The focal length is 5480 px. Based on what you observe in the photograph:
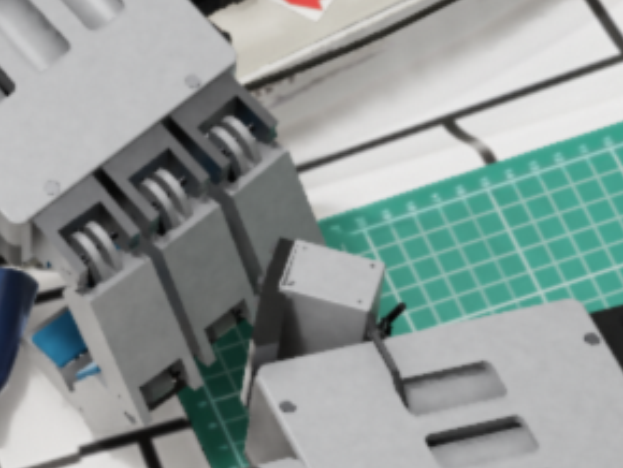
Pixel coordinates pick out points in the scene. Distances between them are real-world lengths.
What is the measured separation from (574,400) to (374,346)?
6.5 centimetres

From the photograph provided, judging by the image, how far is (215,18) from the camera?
6.922 ft

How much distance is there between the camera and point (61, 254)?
6.044 ft

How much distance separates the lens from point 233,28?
6.913 ft

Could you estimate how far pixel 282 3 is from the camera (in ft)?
6.933

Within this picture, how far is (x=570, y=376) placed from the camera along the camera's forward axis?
1721mm

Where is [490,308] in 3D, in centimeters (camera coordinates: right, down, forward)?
(6.5, 2.7, 199.6)

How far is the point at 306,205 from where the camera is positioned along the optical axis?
1.895m

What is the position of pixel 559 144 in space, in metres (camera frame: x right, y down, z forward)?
(0.092, -0.033, 2.038)

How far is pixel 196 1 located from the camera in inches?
82.93

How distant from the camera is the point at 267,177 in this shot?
1.876 m

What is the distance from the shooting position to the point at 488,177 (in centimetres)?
202.9

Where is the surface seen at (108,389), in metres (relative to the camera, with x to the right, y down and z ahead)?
(-0.070, 0.054, 1.899)

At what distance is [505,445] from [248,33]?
0.436 m

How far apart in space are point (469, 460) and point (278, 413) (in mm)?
61
